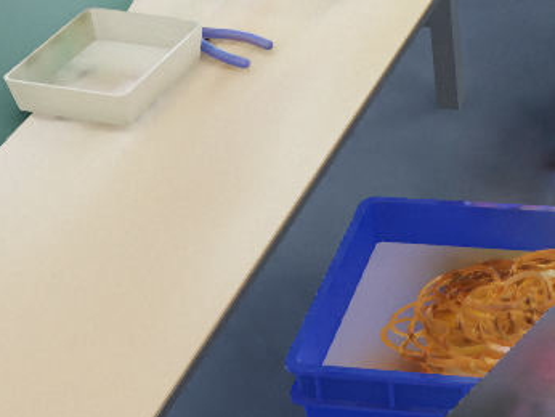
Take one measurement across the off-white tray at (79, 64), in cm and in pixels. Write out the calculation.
Actual size ≈ 16.1 cm
Edge pixels: (27, 56), (181, 75)
Apparent size = sqrt((181 - 27)^2 + (75 - 56)^2) = 155 px
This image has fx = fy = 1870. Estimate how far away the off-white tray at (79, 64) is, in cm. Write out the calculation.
Distance = focal length * actual size / apparent size = 1870 * 16.1 / 155 = 194.2 cm
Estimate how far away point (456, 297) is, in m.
2.54
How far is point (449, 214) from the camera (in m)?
2.67
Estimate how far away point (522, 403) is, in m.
2.00
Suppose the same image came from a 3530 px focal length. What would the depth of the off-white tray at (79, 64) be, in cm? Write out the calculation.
Distance = focal length * actual size / apparent size = 3530 * 16.1 / 155 = 366.7 cm
